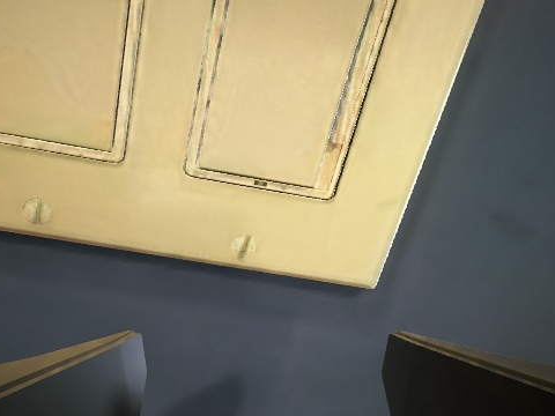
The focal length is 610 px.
The light switch rocker at (313, 41) and the spot at (126, 358) are 0.067m apart.
In this image, the depth of the spot at (223, 139) is roughly 0.124m.
The distance between the lens and the light switch rocker at (313, 41) is 0.116m.
The distance between the lens and the spot at (126, 358) is 0.097m.
The estimated depth of the spot at (125, 43) from the camera is 0.115m.
The actual distance between the spot at (289, 49) and the spot at (125, 43) is close to 0.031m.
